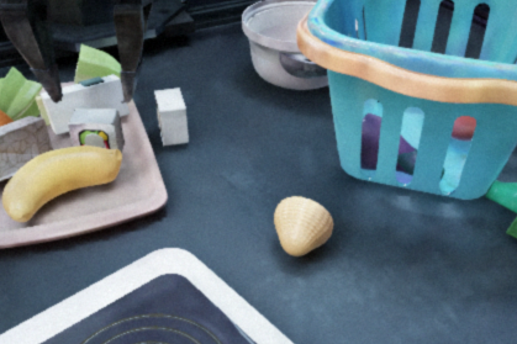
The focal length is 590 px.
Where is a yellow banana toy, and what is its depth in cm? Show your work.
Pixel: (88, 168)
Opposite edges: (2, 202), (115, 149)
Size in pixels = √((115 − 2)² + (202 − 149)²) = 125 px
True size ≈ 9.0 cm
Depth = focal length × true size / size in pixels = 590 × 9.0 / 125 = 42.5 cm
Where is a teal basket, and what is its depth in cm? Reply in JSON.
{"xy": [455, 88], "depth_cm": 34.4}
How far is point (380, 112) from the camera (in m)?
0.55
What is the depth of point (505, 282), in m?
0.39
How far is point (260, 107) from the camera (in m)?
0.57
